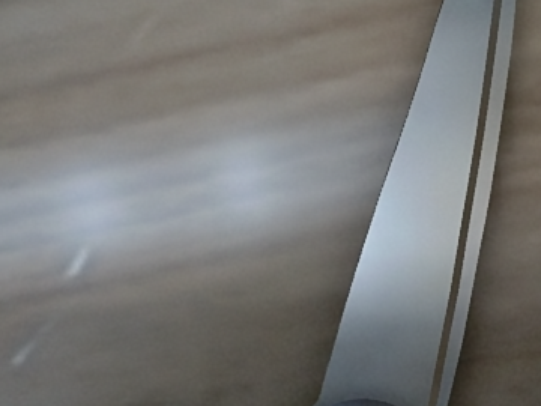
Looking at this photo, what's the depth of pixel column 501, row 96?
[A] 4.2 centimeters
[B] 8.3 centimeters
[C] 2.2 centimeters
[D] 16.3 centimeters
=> [B] 8.3 centimeters
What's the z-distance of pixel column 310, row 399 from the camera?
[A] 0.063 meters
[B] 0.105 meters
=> [B] 0.105 meters
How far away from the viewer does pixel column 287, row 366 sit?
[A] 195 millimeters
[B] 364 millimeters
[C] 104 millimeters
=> [C] 104 millimeters
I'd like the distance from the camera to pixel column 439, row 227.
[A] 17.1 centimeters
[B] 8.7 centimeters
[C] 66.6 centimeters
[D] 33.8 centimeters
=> [B] 8.7 centimeters
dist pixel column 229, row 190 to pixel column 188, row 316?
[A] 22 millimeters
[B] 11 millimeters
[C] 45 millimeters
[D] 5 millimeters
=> [A] 22 millimeters
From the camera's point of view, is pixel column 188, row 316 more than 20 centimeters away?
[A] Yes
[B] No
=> [B] No
